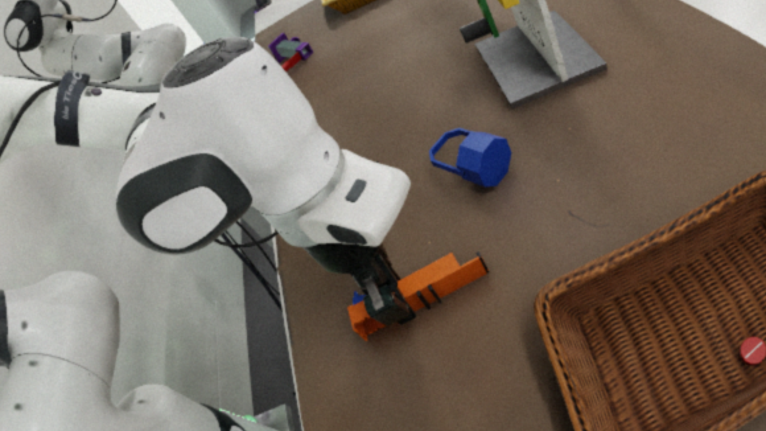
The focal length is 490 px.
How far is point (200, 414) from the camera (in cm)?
50.7
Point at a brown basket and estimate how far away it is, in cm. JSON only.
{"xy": [606, 324], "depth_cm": 41.4}
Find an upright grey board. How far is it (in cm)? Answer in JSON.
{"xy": [540, 57], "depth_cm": 70.4}
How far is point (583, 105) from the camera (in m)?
0.62
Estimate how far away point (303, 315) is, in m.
0.63
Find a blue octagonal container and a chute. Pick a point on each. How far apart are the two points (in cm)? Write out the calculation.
Blue octagonal container: pixel (480, 157), depth ~ 57.0 cm
Chute: pixel (414, 291), depth ~ 52.6 cm
Gap in the image plane ~ 17.3 cm
Depth gap = 57.0 - 52.6 = 4.4 cm
Total distance = sqrt(gap in the image plane**2 + depth gap**2) = sqrt(17.3**2 + 4.4**2) = 17.9 cm
